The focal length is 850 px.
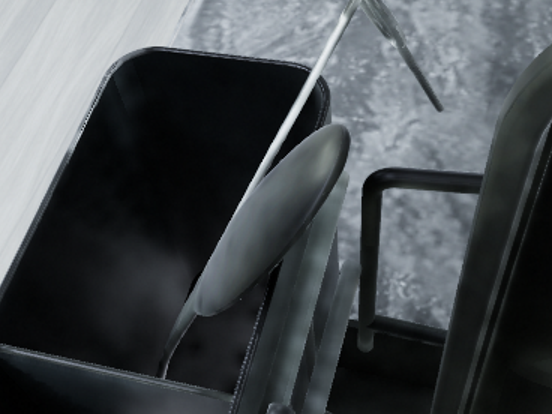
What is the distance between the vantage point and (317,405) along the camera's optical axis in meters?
0.222

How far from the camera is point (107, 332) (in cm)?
24.0

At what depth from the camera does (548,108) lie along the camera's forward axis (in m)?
0.117

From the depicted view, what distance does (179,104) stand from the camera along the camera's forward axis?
238mm

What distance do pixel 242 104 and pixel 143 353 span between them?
0.294ft

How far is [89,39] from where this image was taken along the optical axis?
67.06 inches

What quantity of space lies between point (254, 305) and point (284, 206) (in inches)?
5.28

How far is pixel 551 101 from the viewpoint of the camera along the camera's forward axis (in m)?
0.115

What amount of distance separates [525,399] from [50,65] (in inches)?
60.79

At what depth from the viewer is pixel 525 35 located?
0.437 meters

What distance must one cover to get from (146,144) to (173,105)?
0.015 metres

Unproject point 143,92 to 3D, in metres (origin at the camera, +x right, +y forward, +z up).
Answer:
(-0.036, 0.233, 0.031)

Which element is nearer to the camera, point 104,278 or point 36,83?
point 104,278

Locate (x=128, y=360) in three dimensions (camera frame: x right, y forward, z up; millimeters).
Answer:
(-45, 257, -47)

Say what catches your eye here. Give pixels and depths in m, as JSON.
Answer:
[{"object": "dark utensil", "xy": [237, 260], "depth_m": 0.179}, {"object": "metal utensil", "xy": [386, 18], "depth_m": 0.187}]

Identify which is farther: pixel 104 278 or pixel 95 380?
pixel 104 278

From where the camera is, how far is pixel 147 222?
25.7cm

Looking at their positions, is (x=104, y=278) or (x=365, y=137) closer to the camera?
(x=104, y=278)
